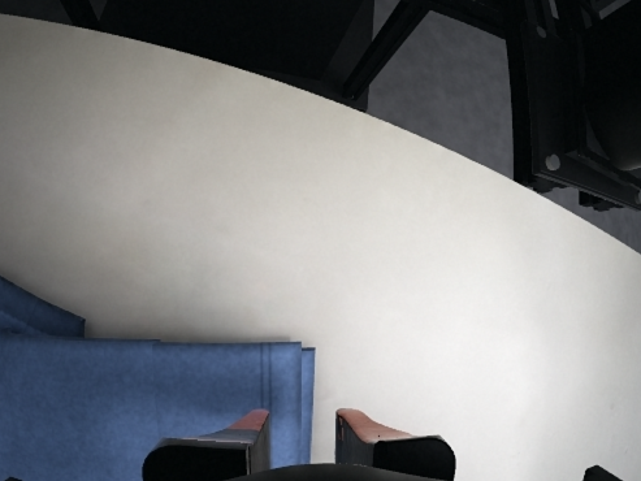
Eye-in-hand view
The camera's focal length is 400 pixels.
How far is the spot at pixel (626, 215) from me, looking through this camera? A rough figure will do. 50 inches
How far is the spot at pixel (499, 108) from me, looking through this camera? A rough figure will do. 45 inches
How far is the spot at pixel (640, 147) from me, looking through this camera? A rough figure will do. 7 inches
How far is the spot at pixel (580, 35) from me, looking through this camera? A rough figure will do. 8 inches
